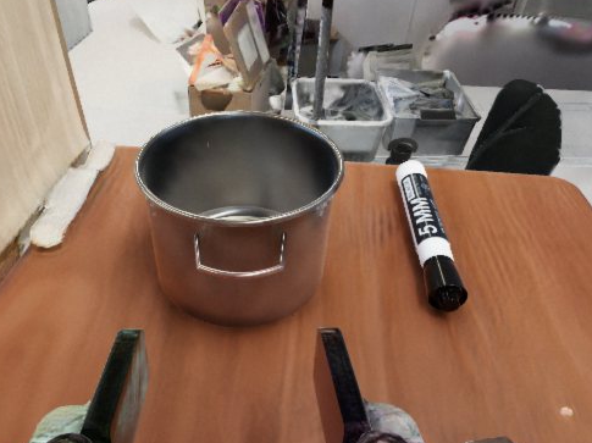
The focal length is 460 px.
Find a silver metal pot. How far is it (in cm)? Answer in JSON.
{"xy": [267, 237], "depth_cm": 18.5}
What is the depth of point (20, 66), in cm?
26.5
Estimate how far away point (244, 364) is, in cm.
20.7
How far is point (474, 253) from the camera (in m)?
0.26
